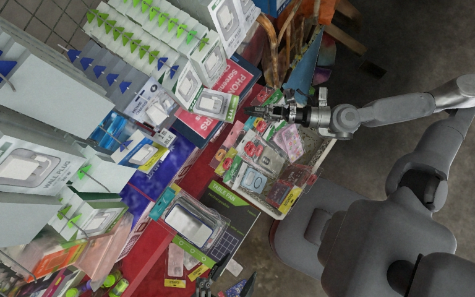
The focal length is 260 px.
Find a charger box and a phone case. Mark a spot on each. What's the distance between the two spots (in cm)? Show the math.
Charger box: at (36, 154), depth ≈ 41.2 cm
Phone case: at (198, 236), depth ≈ 85.2 cm
Offset across the image ≈ 34.2 cm
Depth offset = 85.2 − 41.2 = 44.0 cm
Total distance = √(offset across the image² + depth offset²) = √(34.2² + 44.0²) = 55.7 cm
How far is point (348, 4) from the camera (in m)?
1.77
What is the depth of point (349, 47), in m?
1.76
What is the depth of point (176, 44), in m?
0.63
